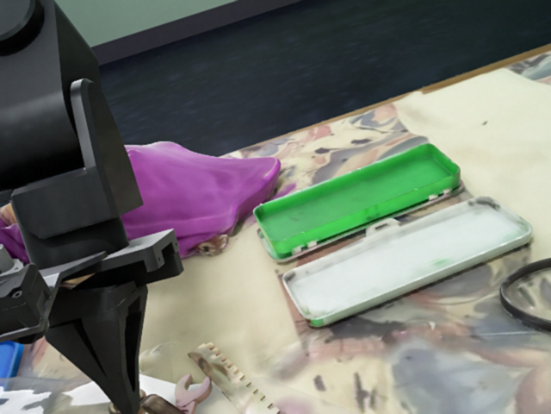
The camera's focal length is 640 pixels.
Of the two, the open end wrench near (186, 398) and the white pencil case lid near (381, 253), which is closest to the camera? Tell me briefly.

The open end wrench is closer.

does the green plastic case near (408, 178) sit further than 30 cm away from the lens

Yes.

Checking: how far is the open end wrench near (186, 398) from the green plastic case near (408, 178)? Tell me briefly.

Looks like 32 cm.

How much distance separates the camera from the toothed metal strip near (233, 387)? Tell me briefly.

It's about 48 cm away.

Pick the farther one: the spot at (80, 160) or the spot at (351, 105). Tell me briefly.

The spot at (351, 105), I'd say.

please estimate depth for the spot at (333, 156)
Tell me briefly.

The camera is 76 cm from the spot at (333, 156).

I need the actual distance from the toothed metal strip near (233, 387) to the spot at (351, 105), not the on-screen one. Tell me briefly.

176 cm or so.

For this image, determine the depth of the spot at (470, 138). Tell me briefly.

It's about 71 cm away.

